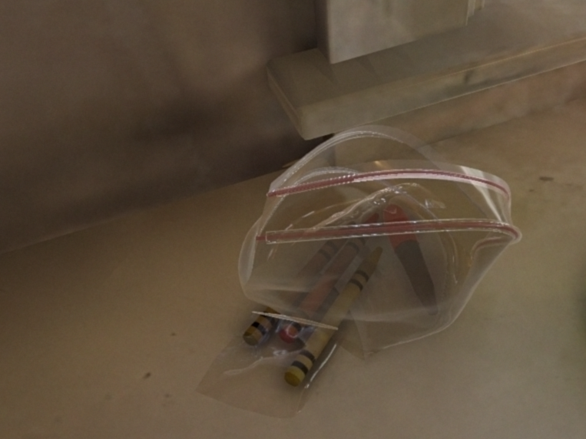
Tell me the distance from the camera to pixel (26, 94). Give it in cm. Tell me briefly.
Roughly 29 centimeters from the viewpoint.
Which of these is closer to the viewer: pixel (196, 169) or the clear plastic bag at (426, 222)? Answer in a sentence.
The clear plastic bag at (426, 222) is closer.
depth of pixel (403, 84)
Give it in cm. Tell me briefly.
30 centimeters or so.
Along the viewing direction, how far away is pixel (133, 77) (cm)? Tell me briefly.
About 30 centimeters.
